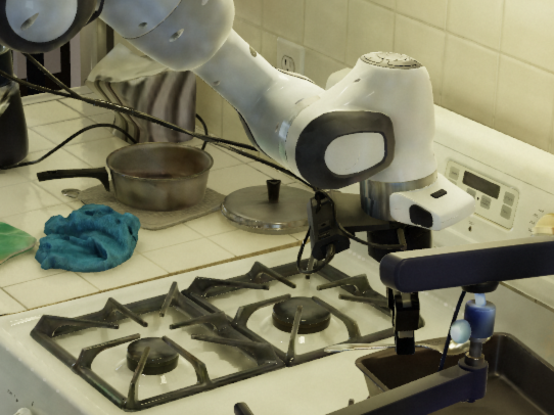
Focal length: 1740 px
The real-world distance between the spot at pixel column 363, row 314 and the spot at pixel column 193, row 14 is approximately 0.79 meters.
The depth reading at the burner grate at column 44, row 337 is 2.25 meters.
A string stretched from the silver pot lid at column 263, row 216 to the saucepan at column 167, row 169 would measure 0.24 meters.
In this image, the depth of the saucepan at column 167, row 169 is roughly 2.76 meters.
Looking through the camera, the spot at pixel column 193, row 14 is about 1.73 meters away.
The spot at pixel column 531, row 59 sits 2.28 meters from the camera.
